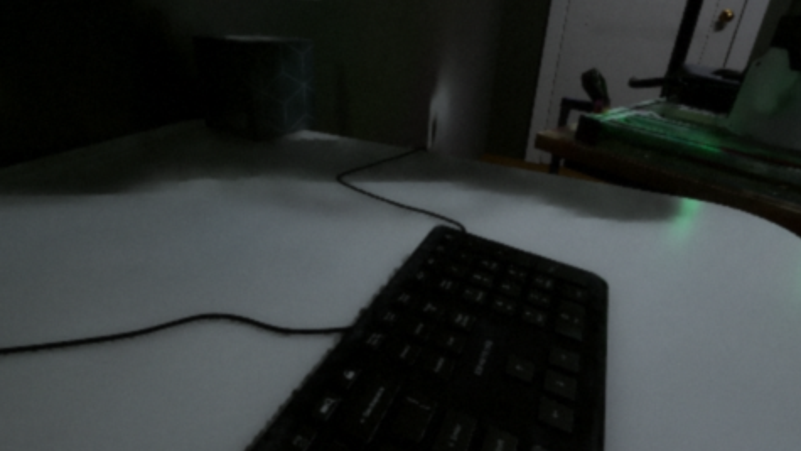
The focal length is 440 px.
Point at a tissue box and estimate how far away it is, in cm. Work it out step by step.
Pixel: (231, 76)
Edges: (201, 89), (315, 84)
Size in pixels = sqrt((315 - 201)**2 + (89 - 84)**2) = 114 px
True size ~ 16.0 cm
Distance = focal length * true size / size in pixels = 440 * 16.0 / 114 = 61.8 cm
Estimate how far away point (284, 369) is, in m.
0.244
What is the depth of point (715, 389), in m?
0.247
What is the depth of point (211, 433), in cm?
20.6
